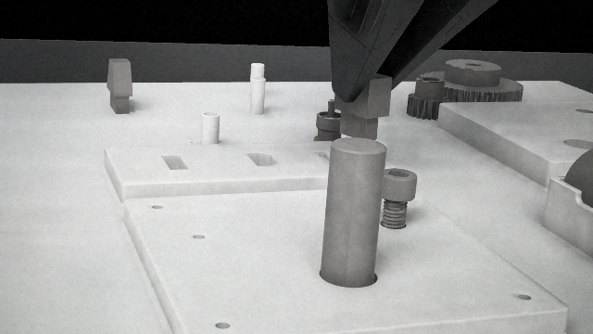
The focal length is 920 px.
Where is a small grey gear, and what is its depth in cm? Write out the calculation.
Position in the image: (429, 101)
Edges: (408, 95), (449, 100)
Apparent size = √((449 - 408)² + (100 - 95)²) = 41 px
True size ≈ 2.3 cm
Distance = focal length · true size / apparent size = 920 · 2.3 / 41 = 51.6 cm
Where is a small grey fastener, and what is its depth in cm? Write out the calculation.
Position in the image: (395, 199)
Edges: (395, 228), (401, 168)
Apparent size = √((401 - 395)² + (228 - 168)²) = 60 px
True size ≈ 2.1 cm
Distance = focal length · true size / apparent size = 920 · 2.1 / 60 = 32.2 cm
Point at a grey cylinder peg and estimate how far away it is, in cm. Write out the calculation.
Position in the image: (355, 224)
Edges: (347, 287), (359, 138)
Apparent size = √((359 - 347)² + (287 - 138)²) = 149 px
True size ≈ 4.3 cm
Distance = focal length · true size / apparent size = 920 · 4.3 / 149 = 26.6 cm
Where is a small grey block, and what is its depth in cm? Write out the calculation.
Position in the image: (119, 101)
Edges: (119, 58), (119, 114)
Apparent size = 114 - 58 = 56 px
True size ≈ 2.8 cm
Distance = focal length · true size / apparent size = 920 · 2.8 / 56 = 46.0 cm
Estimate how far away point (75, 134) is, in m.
0.43
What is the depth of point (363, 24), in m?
0.34
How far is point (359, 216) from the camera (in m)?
0.26
